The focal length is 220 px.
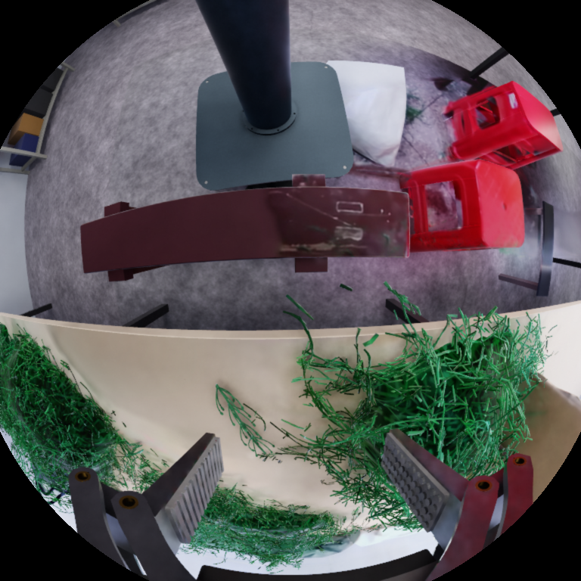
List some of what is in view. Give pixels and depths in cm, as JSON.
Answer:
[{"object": "green plant stem", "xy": [230, 405], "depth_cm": 19.6}, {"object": "dark maroon bench", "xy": [207, 229], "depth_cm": 42.2}, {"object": "red plastic stool", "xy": [483, 145], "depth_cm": 61.4}]

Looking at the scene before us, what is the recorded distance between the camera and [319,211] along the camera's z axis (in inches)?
16.24

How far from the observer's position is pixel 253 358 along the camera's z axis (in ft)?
0.641

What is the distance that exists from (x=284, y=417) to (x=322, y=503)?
0.261 meters

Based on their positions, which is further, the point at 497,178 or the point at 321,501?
the point at 497,178

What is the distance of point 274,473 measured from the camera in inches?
9.44

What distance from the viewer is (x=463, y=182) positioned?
0.505 m

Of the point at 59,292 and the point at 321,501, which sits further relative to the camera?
the point at 59,292

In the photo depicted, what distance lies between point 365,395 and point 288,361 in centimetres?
9.1

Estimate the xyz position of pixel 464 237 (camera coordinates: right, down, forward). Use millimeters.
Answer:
(575, -173, 562)

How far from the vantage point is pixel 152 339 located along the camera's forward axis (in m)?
0.194

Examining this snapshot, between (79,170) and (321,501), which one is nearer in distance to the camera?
(321,501)

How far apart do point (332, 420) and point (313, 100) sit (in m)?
0.872

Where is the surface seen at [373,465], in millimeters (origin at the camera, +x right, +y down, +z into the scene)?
(111, 235, 219)

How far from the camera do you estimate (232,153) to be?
0.622 meters

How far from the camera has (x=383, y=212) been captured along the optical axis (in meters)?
0.410

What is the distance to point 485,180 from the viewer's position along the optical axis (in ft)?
1.441

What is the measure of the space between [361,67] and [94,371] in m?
1.310
